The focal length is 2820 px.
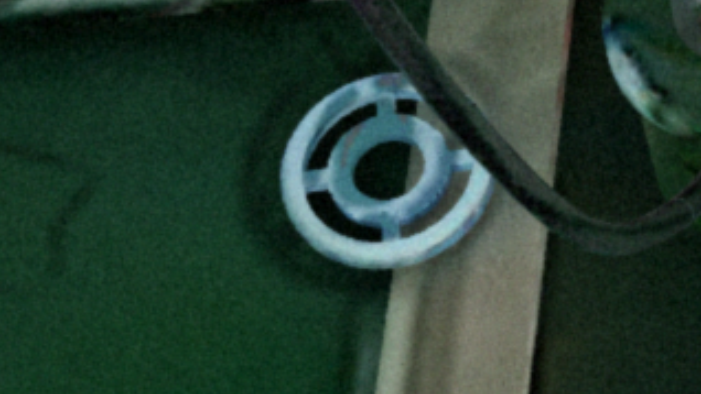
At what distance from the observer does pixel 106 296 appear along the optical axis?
676 millimetres

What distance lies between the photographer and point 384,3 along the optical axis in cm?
37.2

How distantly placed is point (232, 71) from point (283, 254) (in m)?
0.06

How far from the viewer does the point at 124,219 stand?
68.6 cm

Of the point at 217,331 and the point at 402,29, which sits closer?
the point at 402,29

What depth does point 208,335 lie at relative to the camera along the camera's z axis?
0.67 meters

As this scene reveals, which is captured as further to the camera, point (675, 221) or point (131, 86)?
point (131, 86)

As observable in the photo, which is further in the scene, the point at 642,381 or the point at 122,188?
the point at 122,188

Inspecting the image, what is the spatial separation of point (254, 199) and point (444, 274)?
0.186 ft

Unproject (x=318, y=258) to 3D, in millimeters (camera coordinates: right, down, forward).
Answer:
(-8, 15, 669)

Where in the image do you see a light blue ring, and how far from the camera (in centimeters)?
(384,91), 67.4 centimeters

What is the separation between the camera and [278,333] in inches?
26.03

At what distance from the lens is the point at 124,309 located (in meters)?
0.67

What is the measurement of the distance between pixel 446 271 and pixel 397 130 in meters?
0.04

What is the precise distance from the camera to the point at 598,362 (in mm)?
640

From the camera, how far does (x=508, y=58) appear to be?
0.68 meters

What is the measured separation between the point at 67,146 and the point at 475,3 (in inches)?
4.23

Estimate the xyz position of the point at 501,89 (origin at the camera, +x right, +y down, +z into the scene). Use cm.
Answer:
(3.6, -2.6, 67.2)
